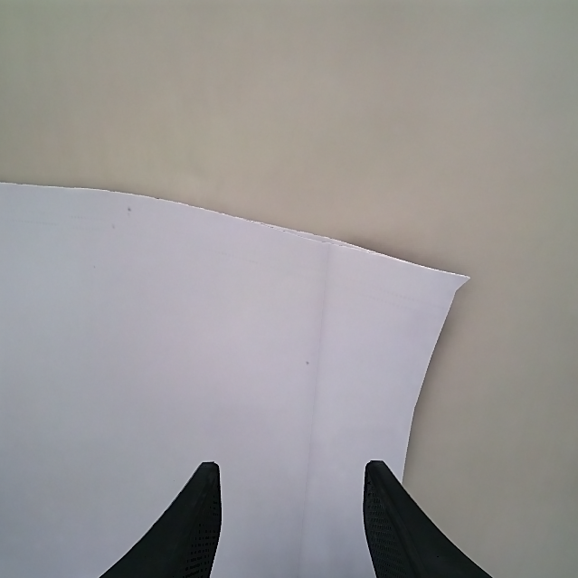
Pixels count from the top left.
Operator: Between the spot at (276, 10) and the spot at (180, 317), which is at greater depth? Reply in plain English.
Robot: Of the spot at (276, 10) and the spot at (180, 317), the one with the larger depth is the spot at (180, 317).
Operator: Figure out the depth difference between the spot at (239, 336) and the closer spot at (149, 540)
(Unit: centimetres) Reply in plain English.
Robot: Measured from the camera, the spot at (239, 336) sits behind the spot at (149, 540) by 16.0 cm.
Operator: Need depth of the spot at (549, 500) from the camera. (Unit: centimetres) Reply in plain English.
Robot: The distance from the camera to the spot at (549, 500) is 25.2 cm.
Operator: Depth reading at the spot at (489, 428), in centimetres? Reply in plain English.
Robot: In this image, the depth of the spot at (489, 428) is roughly 24.3 cm.
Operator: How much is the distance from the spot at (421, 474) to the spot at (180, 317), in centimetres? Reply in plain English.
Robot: Measured point to point, the spot at (421, 474) and the spot at (180, 317) are 19.8 cm apart.
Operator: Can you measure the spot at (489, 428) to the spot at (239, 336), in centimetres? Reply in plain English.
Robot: A string stretched from the spot at (489, 428) to the spot at (239, 336) would measure 17.1 cm.
